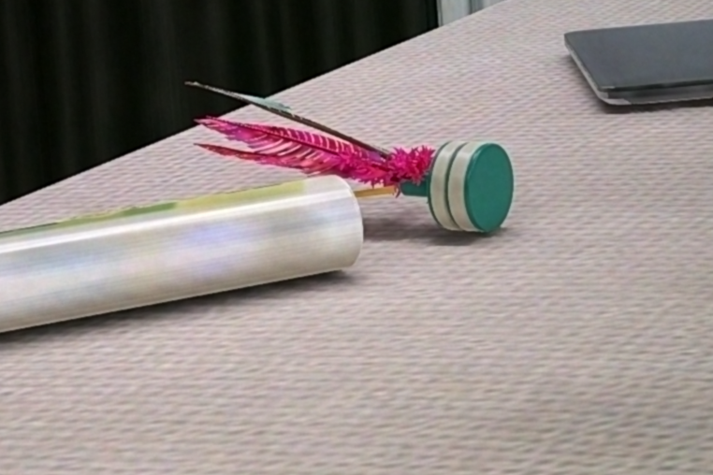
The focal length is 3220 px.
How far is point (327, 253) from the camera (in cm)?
127.8
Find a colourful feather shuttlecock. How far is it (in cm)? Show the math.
Location: (462, 192)
Edges: (227, 136), (512, 194)
Size in the image = √((512 - 227)² + (194 - 136)²) = 291 px
Physical size ≈ 12.7 cm
Depth = focal length · physical size / size in the image = 3220 · 12.7 / 291 = 140.5 cm
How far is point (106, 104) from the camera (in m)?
2.205
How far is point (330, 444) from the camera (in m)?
1.044
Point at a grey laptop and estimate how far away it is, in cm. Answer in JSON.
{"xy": [629, 67], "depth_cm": 165.6}
